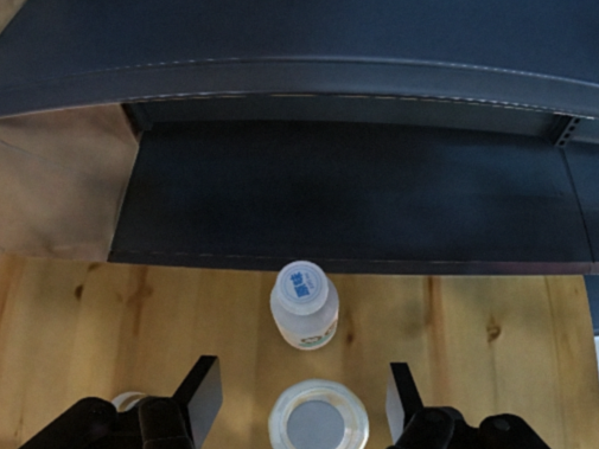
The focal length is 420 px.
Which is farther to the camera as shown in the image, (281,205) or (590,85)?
(281,205)

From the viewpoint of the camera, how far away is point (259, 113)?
807 millimetres

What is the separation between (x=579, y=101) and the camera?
0.297 m

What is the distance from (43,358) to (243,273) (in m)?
0.268

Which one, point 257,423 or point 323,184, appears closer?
point 257,423

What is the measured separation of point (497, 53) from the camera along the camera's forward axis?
30.1 centimetres

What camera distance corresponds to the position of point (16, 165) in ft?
1.490

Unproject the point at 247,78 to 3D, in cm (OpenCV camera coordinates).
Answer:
(-4.3, -11.6, 31.9)

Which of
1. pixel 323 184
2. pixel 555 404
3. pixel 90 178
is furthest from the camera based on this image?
pixel 323 184

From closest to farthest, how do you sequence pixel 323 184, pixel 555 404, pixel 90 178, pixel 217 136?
pixel 555 404
pixel 90 178
pixel 323 184
pixel 217 136

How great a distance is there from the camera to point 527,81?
296 millimetres

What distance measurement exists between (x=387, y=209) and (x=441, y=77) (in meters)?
0.423

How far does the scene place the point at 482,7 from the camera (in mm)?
336

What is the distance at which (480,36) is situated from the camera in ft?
1.026

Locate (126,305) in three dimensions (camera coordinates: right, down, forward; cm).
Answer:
(-19.8, 9.0, 44.0)

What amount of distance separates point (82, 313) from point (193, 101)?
490 mm

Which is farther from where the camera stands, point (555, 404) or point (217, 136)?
point (217, 136)

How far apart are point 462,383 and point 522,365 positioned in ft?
0.239

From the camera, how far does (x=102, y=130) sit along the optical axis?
0.668 meters

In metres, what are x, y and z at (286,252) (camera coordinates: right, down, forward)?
(-0.022, 0.047, 0.687)

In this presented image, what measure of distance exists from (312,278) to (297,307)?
2.5 cm

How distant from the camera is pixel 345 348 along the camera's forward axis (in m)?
0.407

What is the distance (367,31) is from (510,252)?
0.512 meters
